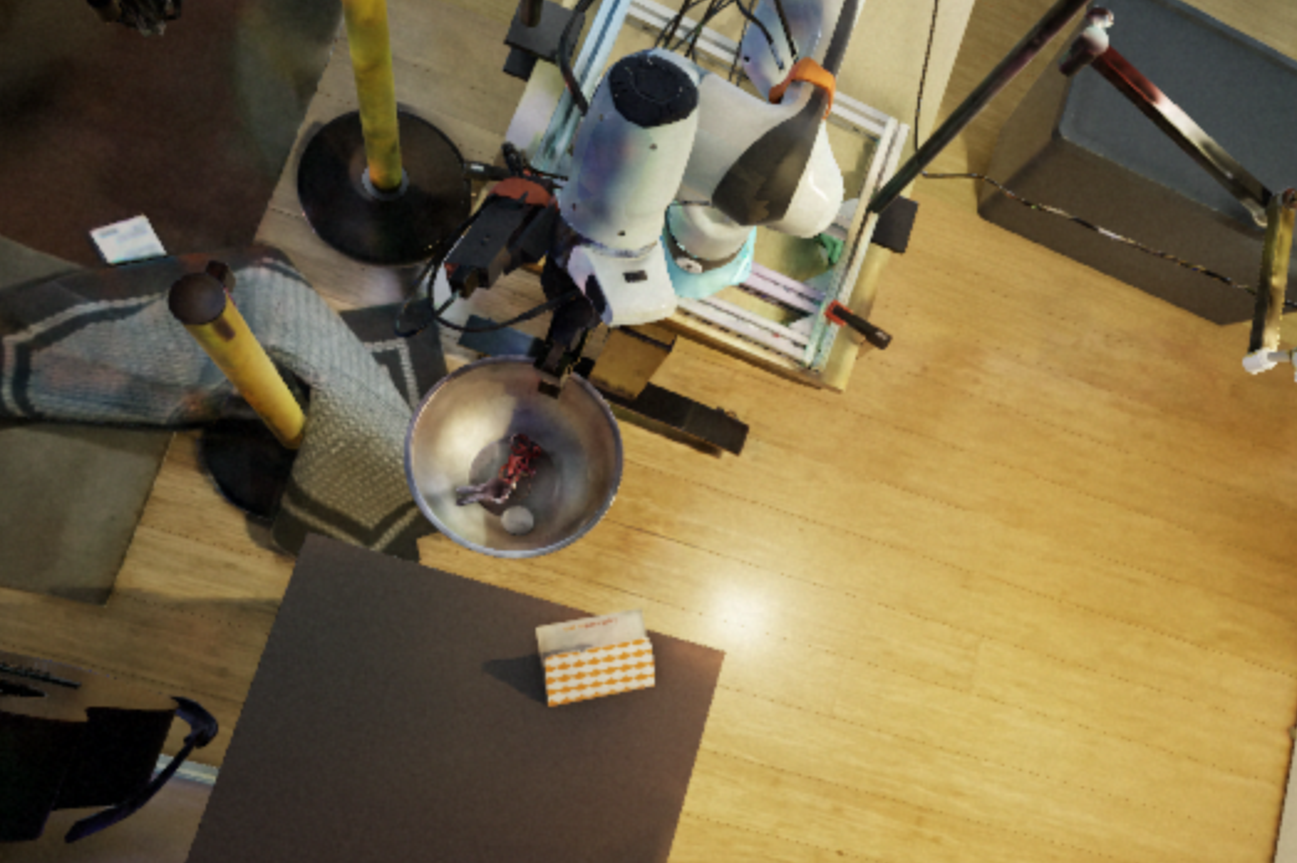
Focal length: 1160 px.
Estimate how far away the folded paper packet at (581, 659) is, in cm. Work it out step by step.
Actual size ≈ 9.4 cm
Opposite edges: (540, 667), (651, 646)
Apparent size = √((651 − 540)² + (667 − 646)²) = 113 px
Distance from the camera = focal length × actual size / apparent size = 1160 × 9.4 / 113 = 96.5 cm
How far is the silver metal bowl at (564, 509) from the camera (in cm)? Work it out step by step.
Actual size ≈ 19.6 cm
Opposite edges: (404, 456), (624, 456)
Apparent size = 624 − 404 = 220 px
Distance from the camera = focal length × actual size / apparent size = 1160 × 19.6 / 220 = 103.3 cm
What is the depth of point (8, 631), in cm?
215.0
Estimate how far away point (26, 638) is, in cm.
215.7
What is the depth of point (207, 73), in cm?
238.8
